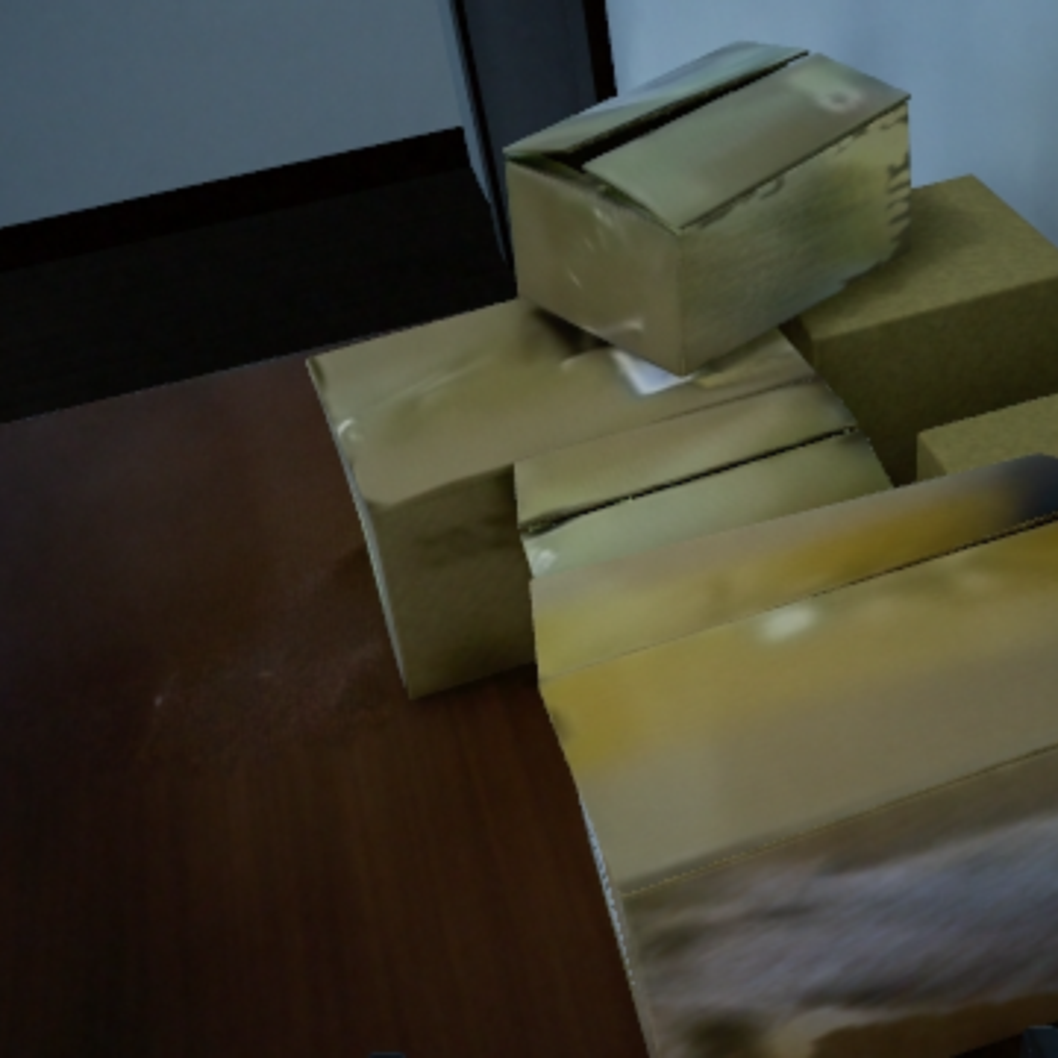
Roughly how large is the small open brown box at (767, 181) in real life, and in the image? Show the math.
Real size ≈ 15.1 cm
Endpoints: (520, 296), (907, 117)
Apparent size = sqrt((907 - 520)^2 + (296 - 117)^2) = 426 px
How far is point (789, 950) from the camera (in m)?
0.301
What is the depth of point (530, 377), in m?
0.460
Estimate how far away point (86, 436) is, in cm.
62.5
